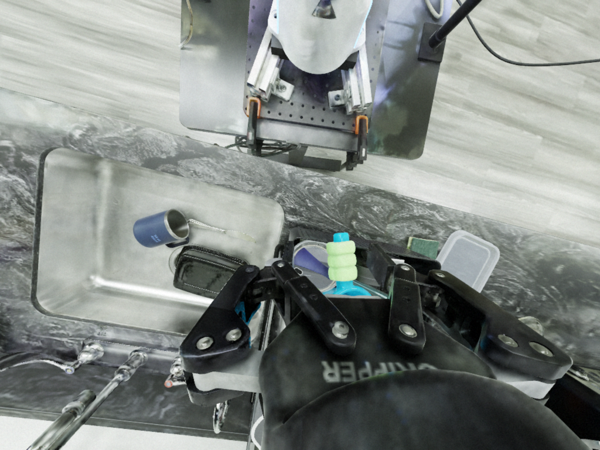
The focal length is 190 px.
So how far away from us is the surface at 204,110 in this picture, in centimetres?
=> It's 43.4 cm away.
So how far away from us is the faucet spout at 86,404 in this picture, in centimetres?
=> It's 25.5 cm away.
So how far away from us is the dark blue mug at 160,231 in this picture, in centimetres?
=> It's 48.6 cm away.
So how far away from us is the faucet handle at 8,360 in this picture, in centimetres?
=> It's 36.1 cm away.
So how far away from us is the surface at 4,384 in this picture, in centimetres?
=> It's 39.4 cm away.
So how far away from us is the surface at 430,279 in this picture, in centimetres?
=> It's 11.4 cm away.
